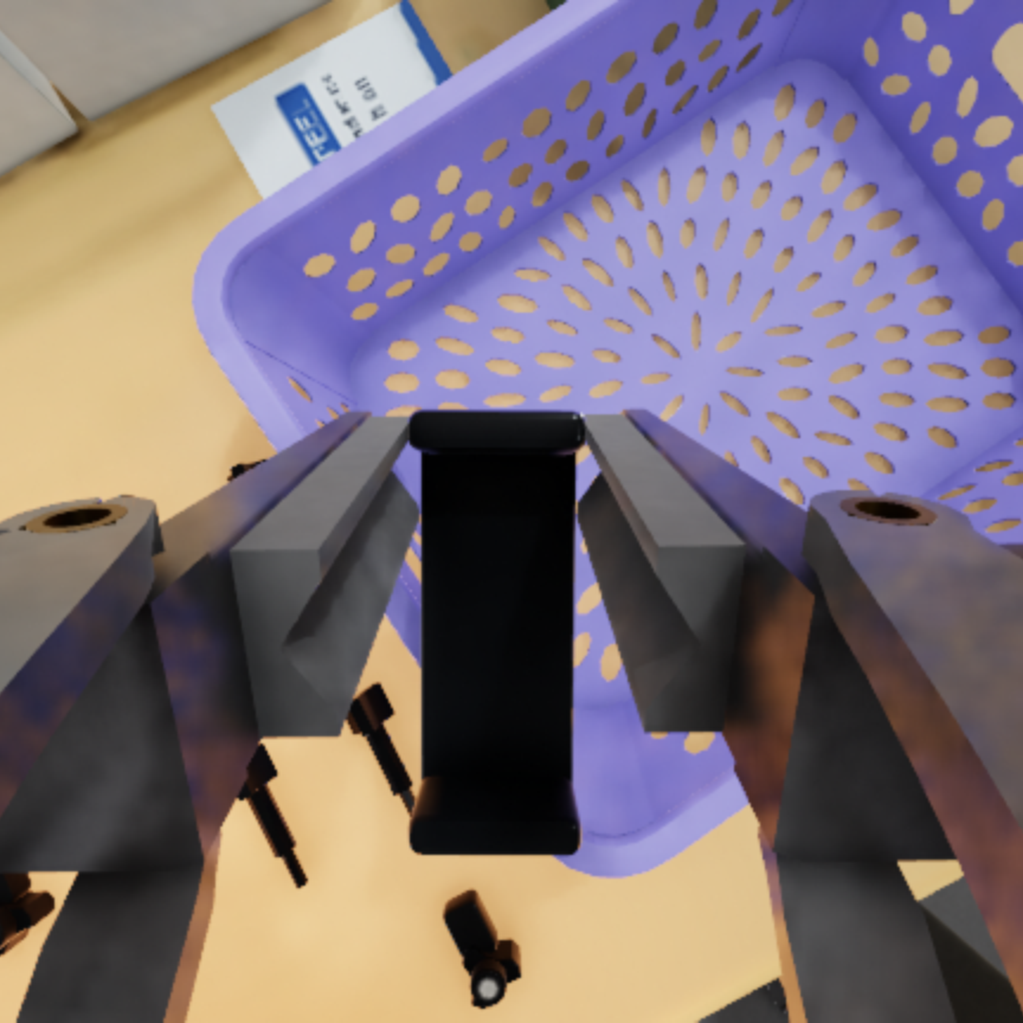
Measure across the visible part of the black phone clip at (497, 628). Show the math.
True size ≈ 7.5 cm
Opposite edges: (497, 410), (497, 854)
Size in pixels = 854 − 410 = 444 px
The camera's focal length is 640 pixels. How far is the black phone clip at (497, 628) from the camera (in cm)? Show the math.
Distance from the camera = focal length × true size ÷ size in pixels = 640 × 7.5 ÷ 444 = 10.8 cm
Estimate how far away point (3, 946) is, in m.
0.196
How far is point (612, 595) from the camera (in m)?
0.081
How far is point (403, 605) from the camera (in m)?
0.149
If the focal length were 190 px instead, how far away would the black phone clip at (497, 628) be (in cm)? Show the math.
Distance from the camera = focal length × true size ÷ size in pixels = 190 × 7.5 ÷ 444 = 3.2 cm
